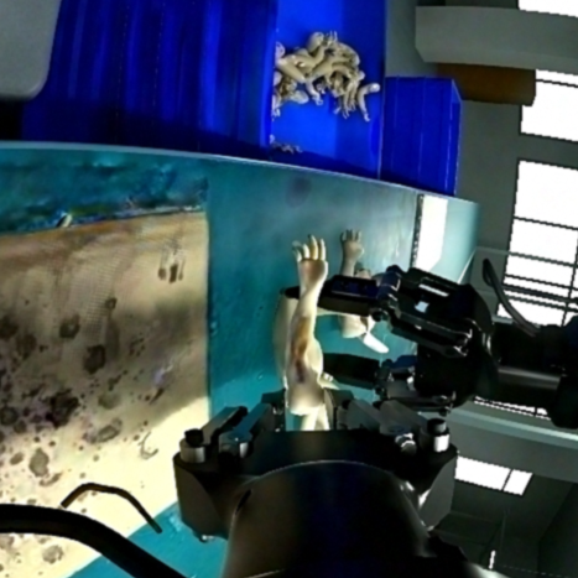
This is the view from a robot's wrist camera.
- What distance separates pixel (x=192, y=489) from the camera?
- 10.3 centimetres
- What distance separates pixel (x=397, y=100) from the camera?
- 146.2 centimetres
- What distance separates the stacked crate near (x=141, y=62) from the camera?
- 42.3 centimetres
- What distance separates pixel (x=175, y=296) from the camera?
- 16.8 centimetres
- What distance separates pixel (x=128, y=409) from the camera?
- 15.2 centimetres
